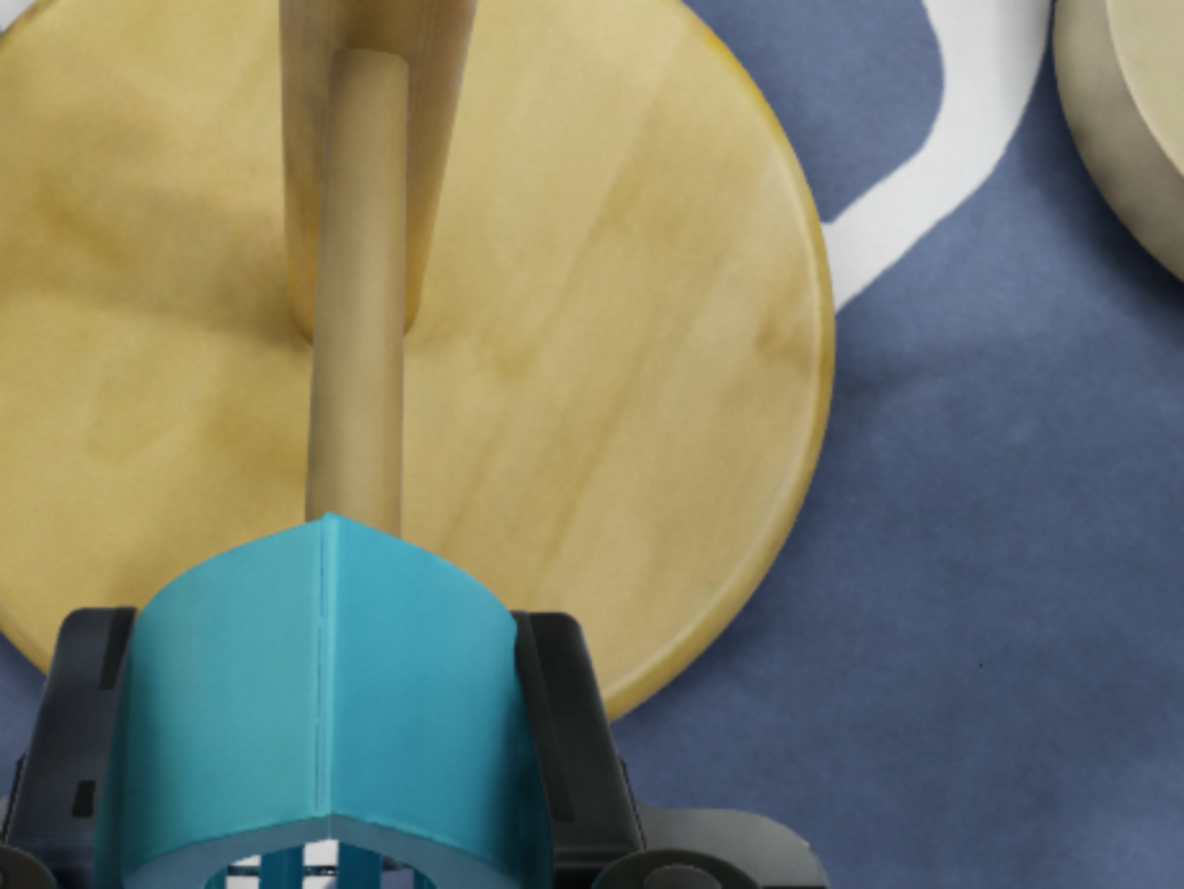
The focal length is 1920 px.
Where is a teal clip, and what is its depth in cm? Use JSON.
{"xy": [298, 660], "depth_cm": 13.5}
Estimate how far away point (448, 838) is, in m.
0.137
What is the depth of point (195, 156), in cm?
33.6
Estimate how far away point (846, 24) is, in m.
0.359
